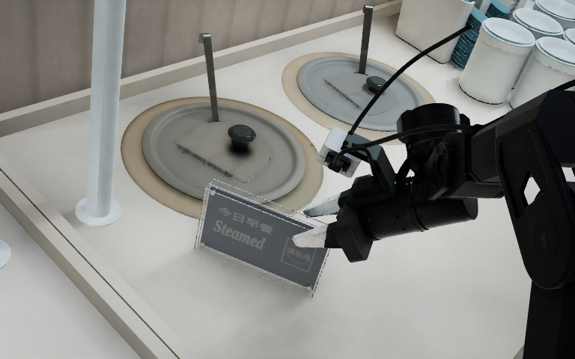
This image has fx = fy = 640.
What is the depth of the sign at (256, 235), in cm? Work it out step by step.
Actual size ≈ 16.1 cm
Edges: (200, 213), (325, 263)
Size in the image = √((325 − 200)² + (263 − 213)²) = 135 px
Depth = focal length × actual size / size in the image = 640 × 16.1 / 135 = 76.3 cm
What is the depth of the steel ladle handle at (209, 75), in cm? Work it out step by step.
Actual size ≈ 13.9 cm
Edges: (204, 33), (216, 121)
Size in the image = √((216 − 204)² + (121 − 33)²) = 89 px
Depth = focal length × actual size / size in the image = 640 × 13.9 / 89 = 100.0 cm
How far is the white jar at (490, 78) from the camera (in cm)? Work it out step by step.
Actual size ≈ 13.4 cm
Edges: (481, 102), (505, 41)
Size in the image = √((505 − 481)² + (102 − 41)²) = 66 px
Depth = focal length × actual size / size in the image = 640 × 13.4 / 66 = 129.9 cm
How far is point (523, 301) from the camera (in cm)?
87.1
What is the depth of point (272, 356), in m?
0.714
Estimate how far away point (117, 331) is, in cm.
69.3
